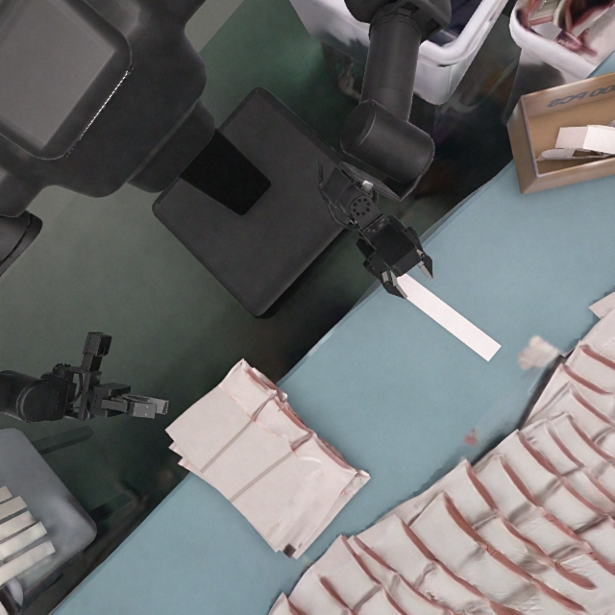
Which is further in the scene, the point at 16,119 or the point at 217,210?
the point at 217,210

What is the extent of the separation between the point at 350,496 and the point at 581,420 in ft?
1.37

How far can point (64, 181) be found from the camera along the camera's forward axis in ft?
2.12

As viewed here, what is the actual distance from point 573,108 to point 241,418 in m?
0.81

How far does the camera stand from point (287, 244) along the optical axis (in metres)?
1.65

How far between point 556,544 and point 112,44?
911 millimetres

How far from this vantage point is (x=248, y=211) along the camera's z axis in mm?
1677

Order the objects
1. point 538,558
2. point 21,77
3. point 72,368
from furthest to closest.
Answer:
point 72,368 → point 538,558 → point 21,77

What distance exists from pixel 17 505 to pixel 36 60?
1.20m

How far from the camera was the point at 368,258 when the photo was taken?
79.9 cm

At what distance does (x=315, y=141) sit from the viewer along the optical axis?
5.386 ft

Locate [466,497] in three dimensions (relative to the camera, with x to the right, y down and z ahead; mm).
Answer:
(267, 318, 864)

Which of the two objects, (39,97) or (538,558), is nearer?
(39,97)

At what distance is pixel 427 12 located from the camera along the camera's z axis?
73.7cm

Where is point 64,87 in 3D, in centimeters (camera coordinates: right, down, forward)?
(-22.6, -20.4, 47.9)

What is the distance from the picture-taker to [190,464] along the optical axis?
101.7 cm

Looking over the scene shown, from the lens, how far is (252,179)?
5.013 feet
